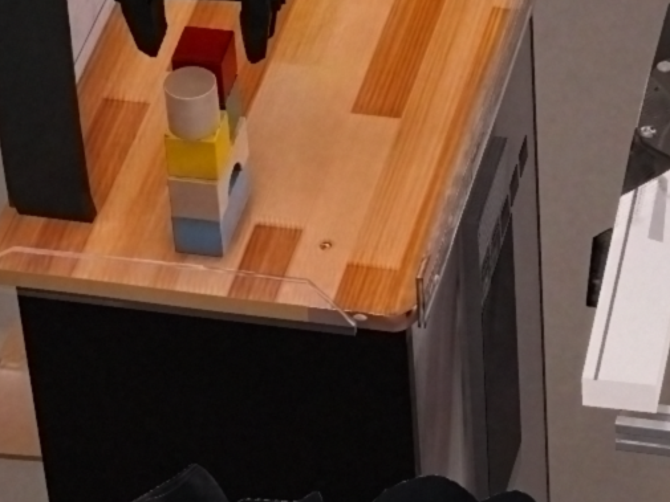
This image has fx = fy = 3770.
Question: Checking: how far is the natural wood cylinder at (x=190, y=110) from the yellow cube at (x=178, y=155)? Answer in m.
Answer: 0.04 metres.

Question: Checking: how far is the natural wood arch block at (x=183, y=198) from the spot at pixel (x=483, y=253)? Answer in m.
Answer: 0.26 metres.

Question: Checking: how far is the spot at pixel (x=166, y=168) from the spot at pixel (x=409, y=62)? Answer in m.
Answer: 0.17 metres.

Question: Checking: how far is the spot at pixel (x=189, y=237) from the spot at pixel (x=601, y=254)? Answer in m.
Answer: 0.24 metres.

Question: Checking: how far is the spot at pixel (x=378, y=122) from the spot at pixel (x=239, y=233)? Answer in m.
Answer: 0.13 metres.

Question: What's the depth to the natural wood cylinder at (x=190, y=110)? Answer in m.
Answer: 2.07 metres.

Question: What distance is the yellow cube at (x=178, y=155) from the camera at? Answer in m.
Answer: 2.09 metres.

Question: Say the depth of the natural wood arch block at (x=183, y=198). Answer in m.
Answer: 2.11 metres.

